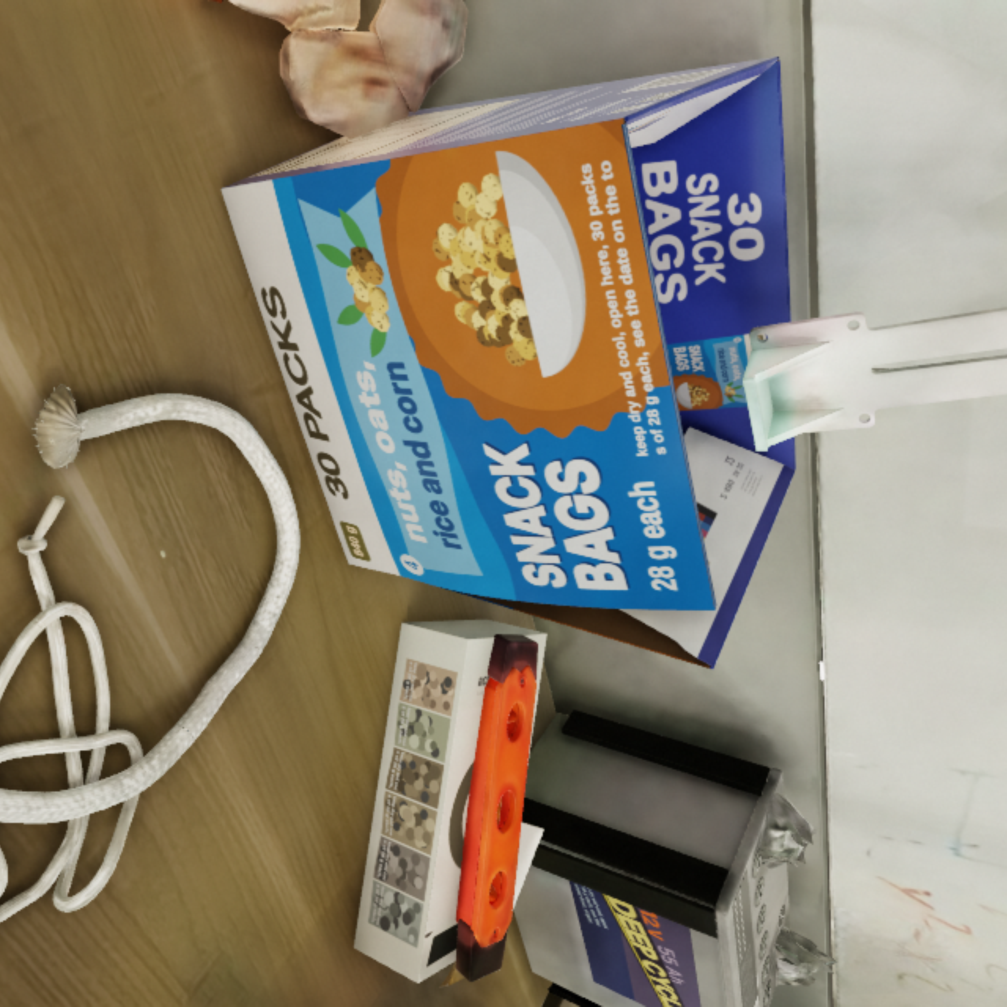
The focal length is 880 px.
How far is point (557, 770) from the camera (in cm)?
76.4
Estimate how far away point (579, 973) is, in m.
0.790
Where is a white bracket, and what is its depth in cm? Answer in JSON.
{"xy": [796, 372], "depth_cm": 43.3}
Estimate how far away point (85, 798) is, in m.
0.403
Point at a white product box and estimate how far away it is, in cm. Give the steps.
Pixel: (422, 847)
Edge pixels: (422, 980), (475, 620)
Apparent span = sqrt((475 - 422)^2 + (980 - 620)^2) = 364 px
Physical span: about 24.0 cm
Depth = focal length * physical span / apparent span = 880 * 24.0 / 364 = 58.0 cm
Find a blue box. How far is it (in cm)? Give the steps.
Pixel: (480, 452)
Edge pixels: (496, 99), (575, 627)
Apparent span = sqrt((575 - 496)^2 + (627 - 99)^2) = 534 px
Physical span: about 27.7 cm
Depth = focal length * physical span / apparent span = 880 * 27.7 / 534 = 45.6 cm
